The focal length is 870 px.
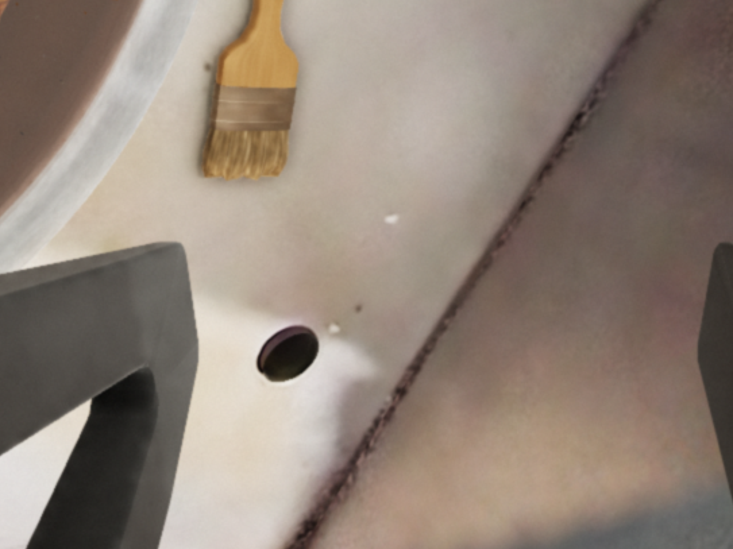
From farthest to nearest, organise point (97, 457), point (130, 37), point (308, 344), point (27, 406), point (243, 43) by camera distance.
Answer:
point (308, 344)
point (243, 43)
point (130, 37)
point (97, 457)
point (27, 406)

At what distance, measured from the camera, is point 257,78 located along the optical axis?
503 millimetres

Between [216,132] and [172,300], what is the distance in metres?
0.436

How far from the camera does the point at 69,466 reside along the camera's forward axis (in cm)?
7.8

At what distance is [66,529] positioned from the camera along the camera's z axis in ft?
0.243

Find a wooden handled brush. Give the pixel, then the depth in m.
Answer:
(249, 112), 0.510 m

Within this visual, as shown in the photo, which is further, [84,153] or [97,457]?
[84,153]

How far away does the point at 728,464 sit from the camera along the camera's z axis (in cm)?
8.3

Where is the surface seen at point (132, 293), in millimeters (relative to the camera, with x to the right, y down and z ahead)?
(-19, 2, 74)

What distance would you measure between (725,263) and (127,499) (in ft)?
0.196

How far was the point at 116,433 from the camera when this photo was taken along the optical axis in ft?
0.261

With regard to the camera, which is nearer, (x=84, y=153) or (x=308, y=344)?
(x=84, y=153)

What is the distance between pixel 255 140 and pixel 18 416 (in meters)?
0.477

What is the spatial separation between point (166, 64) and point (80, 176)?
55mm

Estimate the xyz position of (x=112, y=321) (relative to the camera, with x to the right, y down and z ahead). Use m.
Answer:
(-0.020, 0.004, 0.070)

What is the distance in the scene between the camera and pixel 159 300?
8.2 centimetres

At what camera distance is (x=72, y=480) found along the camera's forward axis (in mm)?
77

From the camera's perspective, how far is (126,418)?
8.0 cm
